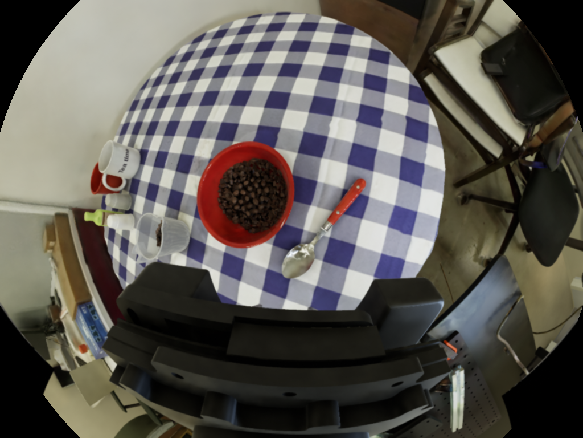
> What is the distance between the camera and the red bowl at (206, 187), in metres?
The red bowl at (206, 187) sits about 0.331 metres away.
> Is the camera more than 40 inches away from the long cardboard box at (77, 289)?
no
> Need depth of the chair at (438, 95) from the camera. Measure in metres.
Approximately 0.560 metres.
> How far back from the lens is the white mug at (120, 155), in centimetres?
Roughly 36.9 centimetres from the viewpoint.
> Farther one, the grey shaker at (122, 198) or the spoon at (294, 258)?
The grey shaker.
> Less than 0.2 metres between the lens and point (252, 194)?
no
